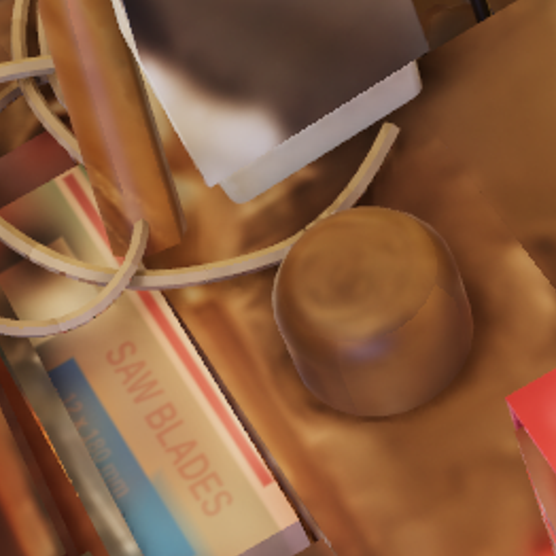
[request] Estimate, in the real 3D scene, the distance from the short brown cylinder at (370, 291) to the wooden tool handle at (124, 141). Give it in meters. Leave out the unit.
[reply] 0.13
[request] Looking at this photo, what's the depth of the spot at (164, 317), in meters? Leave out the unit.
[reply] 1.24
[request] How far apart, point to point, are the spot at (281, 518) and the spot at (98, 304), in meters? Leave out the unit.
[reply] 0.12
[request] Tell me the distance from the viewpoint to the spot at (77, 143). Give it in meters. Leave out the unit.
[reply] 1.27
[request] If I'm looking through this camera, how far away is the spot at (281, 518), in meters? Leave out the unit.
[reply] 1.17
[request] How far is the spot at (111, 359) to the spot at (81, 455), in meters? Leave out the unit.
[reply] 0.05
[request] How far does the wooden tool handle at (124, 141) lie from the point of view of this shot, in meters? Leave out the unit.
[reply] 1.23
